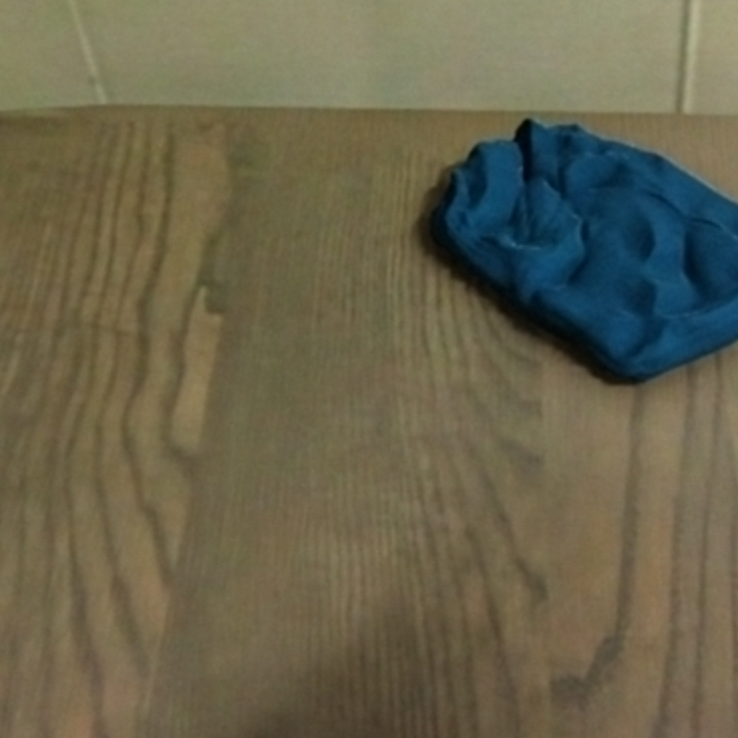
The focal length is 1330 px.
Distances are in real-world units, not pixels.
The point at <487, 491> from the point at <151, 342>, distance? Tell me briefly.
Answer: About 0.212 m, straight-line.
Please verify whether the lens is less than 1.6 m from the point at <151, 342>. Write 1 for yes and 0 for no.
Answer: 1
Compute the depth of the point at <535, 429> in camera coordinates. Tell me briefly.
Answer: Approximately 0.700 m.
Depth of the point at <568, 594> from the viewer? Tell me briefly.
Answer: About 0.637 m.
please estimate depth for the point at <487, 491>
Tell me briefly.
Answer: It's 0.676 m away.
